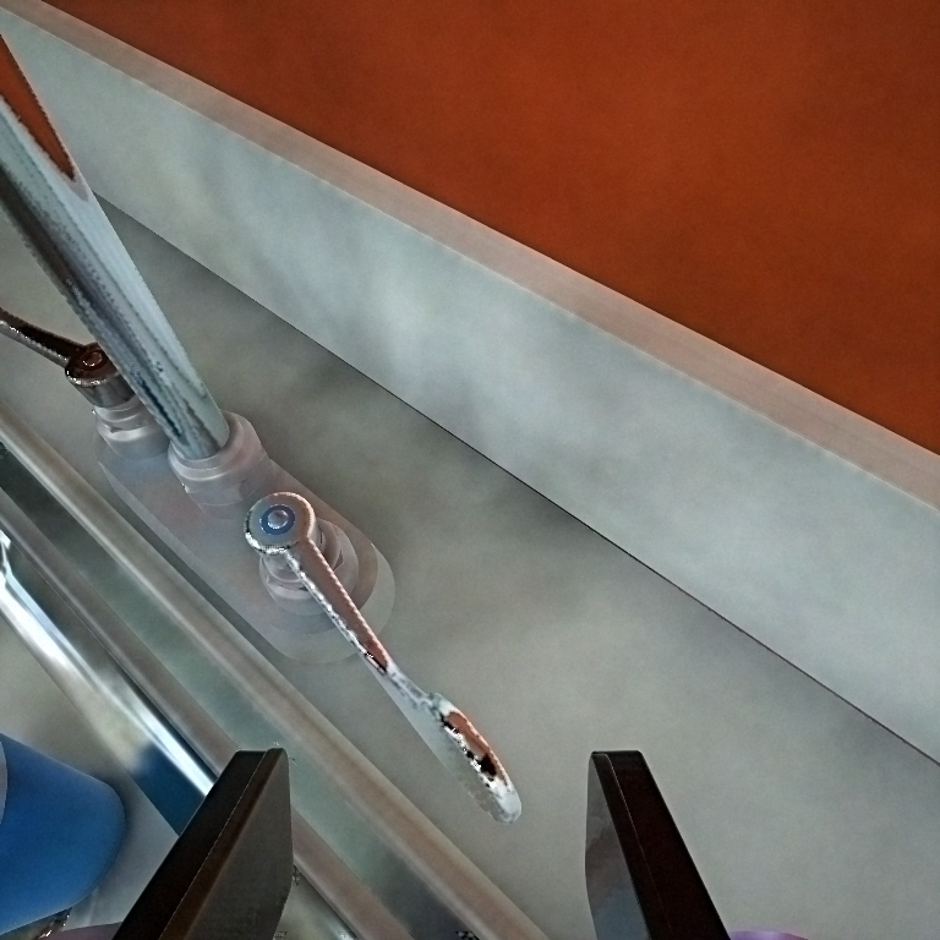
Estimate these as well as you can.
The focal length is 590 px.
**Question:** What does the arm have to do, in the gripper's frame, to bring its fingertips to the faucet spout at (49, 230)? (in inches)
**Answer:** The gripper should go 3.4 inches left, 3.7 inches up and 2.0 inches forward.

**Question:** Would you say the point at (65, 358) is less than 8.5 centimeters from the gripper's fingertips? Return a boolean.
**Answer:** False

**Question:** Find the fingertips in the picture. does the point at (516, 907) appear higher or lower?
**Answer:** In the picture, the point at (516, 907) appears lower than the fingertips.

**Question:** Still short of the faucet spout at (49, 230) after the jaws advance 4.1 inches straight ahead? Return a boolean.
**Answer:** False

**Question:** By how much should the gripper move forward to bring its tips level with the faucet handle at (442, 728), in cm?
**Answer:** 2.5 centimeters along the approach axis.

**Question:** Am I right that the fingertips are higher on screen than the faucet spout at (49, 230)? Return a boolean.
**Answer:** False.

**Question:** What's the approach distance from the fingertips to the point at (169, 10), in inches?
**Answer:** About 6.7 inches along the axis.

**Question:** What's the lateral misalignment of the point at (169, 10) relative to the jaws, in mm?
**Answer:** Just about 113 millimeters left.

